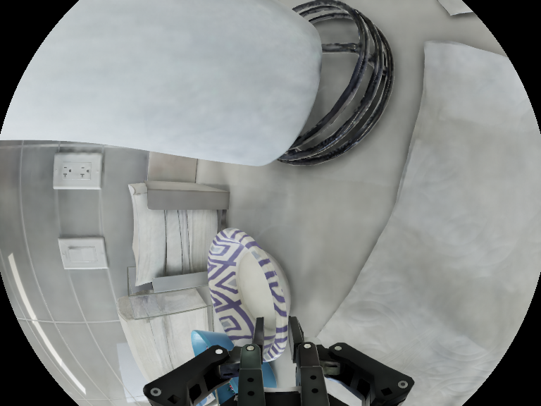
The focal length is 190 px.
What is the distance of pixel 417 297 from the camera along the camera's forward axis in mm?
80

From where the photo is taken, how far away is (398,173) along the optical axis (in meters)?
0.099

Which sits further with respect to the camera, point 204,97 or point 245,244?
point 245,244

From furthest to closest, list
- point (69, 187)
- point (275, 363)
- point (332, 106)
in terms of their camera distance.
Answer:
point (69, 187), point (275, 363), point (332, 106)

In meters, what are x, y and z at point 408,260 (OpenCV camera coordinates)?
(0.081, 0.034, 0.090)

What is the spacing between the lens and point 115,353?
11.14 inches

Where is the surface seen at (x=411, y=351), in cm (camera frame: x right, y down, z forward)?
(9.4, 9.8, 7.5)

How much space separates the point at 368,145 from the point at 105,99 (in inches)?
5.81

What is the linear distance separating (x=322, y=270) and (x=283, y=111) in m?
0.118

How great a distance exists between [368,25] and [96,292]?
58.4 cm

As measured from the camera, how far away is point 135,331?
230mm

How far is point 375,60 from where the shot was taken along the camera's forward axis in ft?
0.271

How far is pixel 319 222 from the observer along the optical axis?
146 mm

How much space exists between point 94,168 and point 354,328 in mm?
444

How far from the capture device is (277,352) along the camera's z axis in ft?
0.420

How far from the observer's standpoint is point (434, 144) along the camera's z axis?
7.4 centimetres

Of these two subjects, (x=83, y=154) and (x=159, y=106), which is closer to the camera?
(x=159, y=106)
